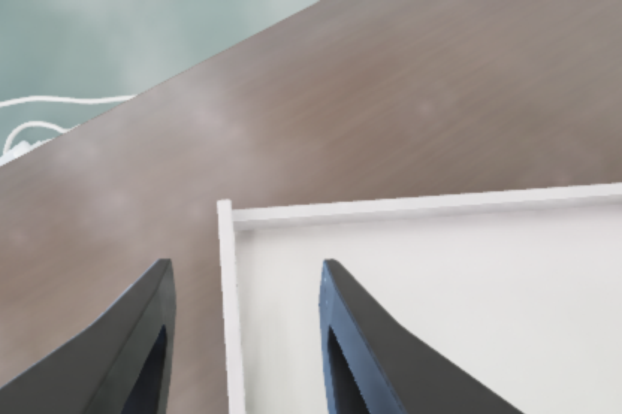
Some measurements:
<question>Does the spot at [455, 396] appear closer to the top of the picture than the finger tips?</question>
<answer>no</answer>
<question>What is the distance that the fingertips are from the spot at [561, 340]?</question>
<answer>10.8 centimeters</answer>
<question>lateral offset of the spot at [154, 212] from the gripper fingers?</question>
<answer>left 4.5 centimeters</answer>
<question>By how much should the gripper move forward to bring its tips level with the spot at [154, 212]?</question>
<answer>11.8 centimeters</answer>
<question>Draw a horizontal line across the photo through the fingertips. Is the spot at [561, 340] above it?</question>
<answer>no</answer>
